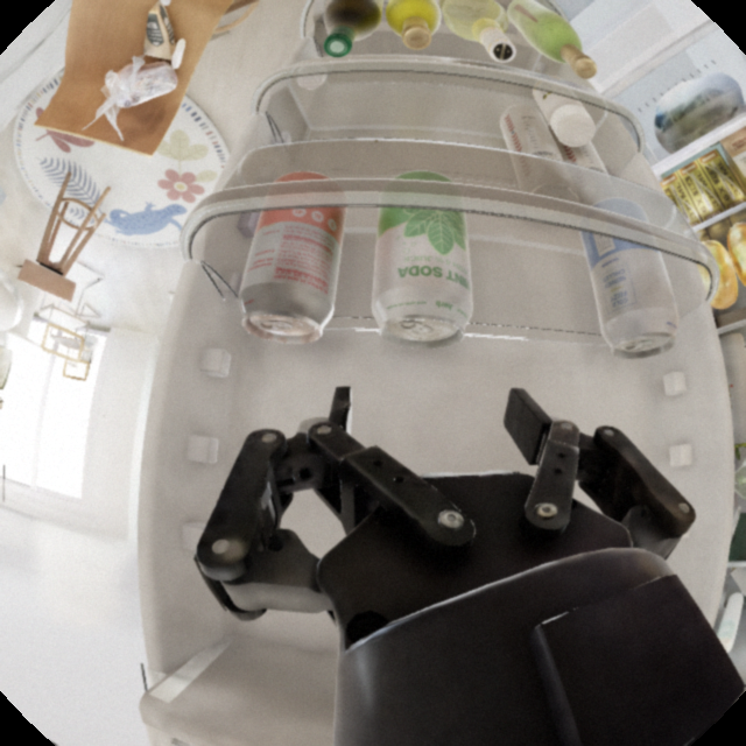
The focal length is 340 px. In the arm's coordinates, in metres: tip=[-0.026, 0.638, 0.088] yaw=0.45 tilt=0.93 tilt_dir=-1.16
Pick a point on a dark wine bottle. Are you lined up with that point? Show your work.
Dark wine bottle: pixel (338, 16)
Spot straight below the gripper: (429, 300)
Error right in the image ≈ -0.095 m
Error up in the image ≈ 0.050 m
Image right, in the arm's axes = (cos(yaw), sin(yaw)) = (cos(0.45), sin(0.45)) = (0.900, 0.435)
Image up, in the arm's axes = (-sin(yaw), cos(yaw)) = (-0.435, 0.900)
Move = error right × image right + error up × image up = -0.095 × (0.900, 0.435) + 0.050 × (-0.435, 0.900) = (-0.107, 0.004) m
Goal = tip + move = (-0.026, 0.638) + (-0.107, 0.004) = (-0.133, 0.642) m
Distance to move = √((-0.107)² + 0.004²) = 0.107 m
Lined up (within 0.02 m)? 0.107 ≥ 0.02, so no
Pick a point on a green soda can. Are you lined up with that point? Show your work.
Green soda can: pixel (441, 308)
Spot straight below the gripper: (429, 300)
Error right in the image ≈ 0.008 m
Error up in the image ≈ -0.003 m
Image right, in the arm's axes = (cos(yaw), sin(yaw)) = (cos(0.45), sin(0.45)) = (0.900, 0.435)
Image up, in the arm's axes = (-sin(yaw), cos(yaw)) = (-0.435, 0.900)
Move = error right × image right + error up × image up = 0.008 × (0.900, 0.435) + (-0.003) × (-0.435, 0.900) = (0.009, 0.001) m
Goal = tip + move = (-0.026, 0.638) + (0.009, 0.001) = (-0.017, 0.639) m
Distance to move = √(0.009² + 0.001²) = 0.009 m
Lined up (within 0.02 m)? 0.009 < 0.02, so yes
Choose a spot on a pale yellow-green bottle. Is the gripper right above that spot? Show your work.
Pale yellow-green bottle: pixel (476, 23)
Spot straight below the gripper: (429, 300)
Error right in the image ≈ 0.060 m
Error up in the image ≈ 0.059 m
Image right, in the arm's axes = (cos(yaw), sin(yaw)) = (cos(0.45), sin(0.45)) = (0.900, 0.435)
Image up, in the arm's axes = (-sin(yaw), cos(yaw)) = (-0.435, 0.900)
Move = error right × image right + error up × image up = 0.060 × (0.900, 0.435) + 0.059 × (-0.435, 0.900) = (0.028, 0.079) m
Goal = tip + move = (-0.026, 0.638) + (0.028, 0.079) = (0.002, 0.717) m
Distance to move = √(0.028² + 0.079²) = 0.084 m
Lined up (within 0.02 m)? 0.084 ≥ 0.02, so no
